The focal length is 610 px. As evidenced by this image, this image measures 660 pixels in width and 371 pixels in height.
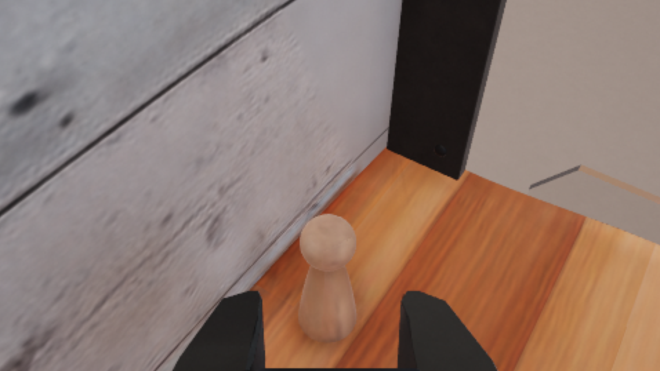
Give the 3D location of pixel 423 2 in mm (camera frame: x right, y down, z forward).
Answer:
(39, -76, 251)

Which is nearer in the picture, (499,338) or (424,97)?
(499,338)

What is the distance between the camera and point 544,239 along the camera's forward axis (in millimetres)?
282

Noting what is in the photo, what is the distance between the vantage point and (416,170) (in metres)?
0.311

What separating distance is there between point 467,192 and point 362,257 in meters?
0.066

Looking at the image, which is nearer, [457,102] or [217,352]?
[217,352]

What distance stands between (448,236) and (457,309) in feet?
0.126

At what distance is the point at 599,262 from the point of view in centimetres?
27.3

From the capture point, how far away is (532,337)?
248mm

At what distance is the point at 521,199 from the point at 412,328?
17.2 cm

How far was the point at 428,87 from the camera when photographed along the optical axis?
0.278 meters

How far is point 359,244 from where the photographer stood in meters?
0.279

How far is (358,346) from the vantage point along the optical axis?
0.803ft

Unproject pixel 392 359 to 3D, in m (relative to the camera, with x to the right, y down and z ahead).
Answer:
(0.025, 0.069, 0.241)

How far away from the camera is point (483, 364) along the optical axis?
0.132m

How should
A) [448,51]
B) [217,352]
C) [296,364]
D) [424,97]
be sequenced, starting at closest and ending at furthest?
[217,352], [296,364], [448,51], [424,97]

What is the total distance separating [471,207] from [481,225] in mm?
11
